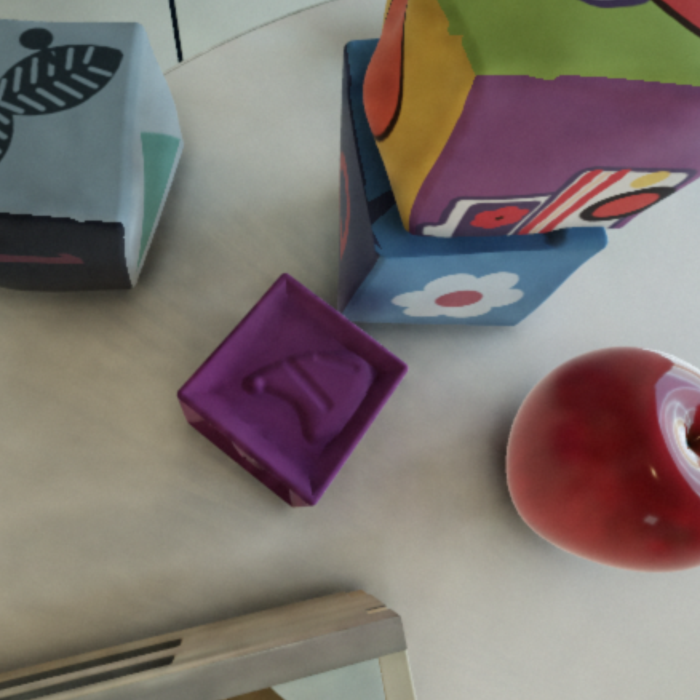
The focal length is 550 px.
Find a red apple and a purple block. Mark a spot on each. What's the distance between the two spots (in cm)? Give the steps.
Red apple: pixel (576, 469), depth ≈ 17.6 cm
Purple block: pixel (302, 414), depth ≈ 17.4 cm
Offset across the image ≈ 8.8 cm
Depth offset = 17.6 - 17.4 = 0.2 cm
Distance = sqrt(offset across the image^2 + depth offset^2) = sqrt(8.8^2 + 0.2^2) = 8.8 cm
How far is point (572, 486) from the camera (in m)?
0.177
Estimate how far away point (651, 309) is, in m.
0.271
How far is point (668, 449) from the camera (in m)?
0.165
